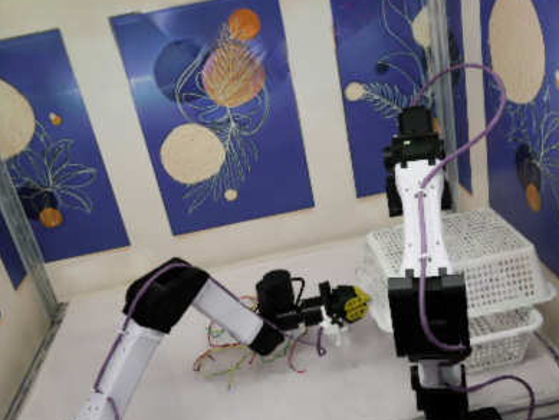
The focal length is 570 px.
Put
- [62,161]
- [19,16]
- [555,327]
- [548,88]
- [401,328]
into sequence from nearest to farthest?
[401,328] → [548,88] → [555,327] → [19,16] → [62,161]

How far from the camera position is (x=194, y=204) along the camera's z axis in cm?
163.2

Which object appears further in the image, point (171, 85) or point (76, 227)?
point (76, 227)

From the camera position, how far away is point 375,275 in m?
1.155

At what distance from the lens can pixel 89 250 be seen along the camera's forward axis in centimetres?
166.1

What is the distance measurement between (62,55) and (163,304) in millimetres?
824

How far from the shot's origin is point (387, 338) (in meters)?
1.263

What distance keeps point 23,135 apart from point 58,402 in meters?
0.685

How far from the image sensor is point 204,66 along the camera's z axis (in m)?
1.484

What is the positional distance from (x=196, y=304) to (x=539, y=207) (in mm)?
706

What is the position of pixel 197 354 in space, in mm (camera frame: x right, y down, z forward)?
(-190, 335, 1345)

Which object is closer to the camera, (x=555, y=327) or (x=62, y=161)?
(x=555, y=327)

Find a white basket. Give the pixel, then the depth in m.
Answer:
(539, 282), 1.079 m

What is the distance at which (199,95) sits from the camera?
4.959 ft

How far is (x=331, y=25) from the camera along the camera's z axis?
1.468m

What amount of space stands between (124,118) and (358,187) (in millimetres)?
675

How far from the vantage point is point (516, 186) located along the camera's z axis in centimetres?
124.2

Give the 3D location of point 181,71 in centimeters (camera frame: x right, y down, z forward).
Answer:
(-25.3, -35.9, 148.4)
